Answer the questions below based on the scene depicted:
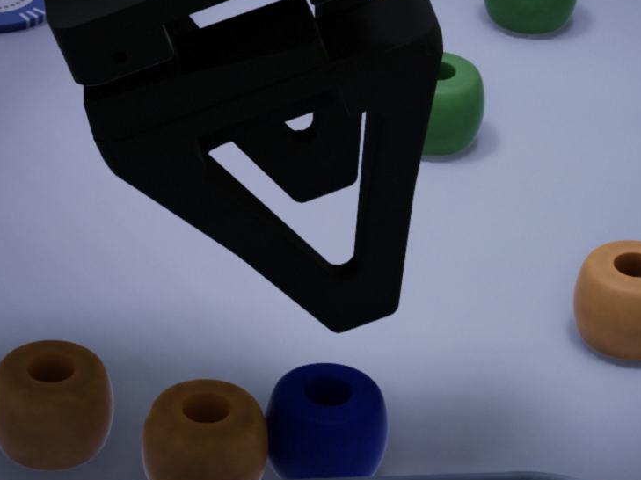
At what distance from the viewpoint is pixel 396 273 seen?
53.8cm

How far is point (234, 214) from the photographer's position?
0.513m

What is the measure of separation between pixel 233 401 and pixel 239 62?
4.93 inches

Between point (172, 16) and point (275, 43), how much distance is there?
0.081 ft

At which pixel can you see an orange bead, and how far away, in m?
(46, 418), 0.588 m

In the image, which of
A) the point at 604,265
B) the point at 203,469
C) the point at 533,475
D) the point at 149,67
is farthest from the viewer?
the point at 604,265

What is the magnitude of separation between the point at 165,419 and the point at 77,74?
126mm

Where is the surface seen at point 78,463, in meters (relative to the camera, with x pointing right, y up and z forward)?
(-0.055, -0.051, 0.598)

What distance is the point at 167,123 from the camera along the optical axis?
489mm

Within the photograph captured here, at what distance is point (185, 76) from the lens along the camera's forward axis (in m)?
0.485

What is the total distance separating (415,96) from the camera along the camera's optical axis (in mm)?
499

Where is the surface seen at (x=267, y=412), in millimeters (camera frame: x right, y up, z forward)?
(-12, -39, 595)

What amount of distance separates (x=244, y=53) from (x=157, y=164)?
27 millimetres

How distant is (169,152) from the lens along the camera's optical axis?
0.493 metres

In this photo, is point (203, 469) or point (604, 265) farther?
point (604, 265)

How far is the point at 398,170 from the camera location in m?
0.516

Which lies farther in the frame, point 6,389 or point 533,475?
point 6,389

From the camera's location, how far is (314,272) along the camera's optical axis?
1.746 ft
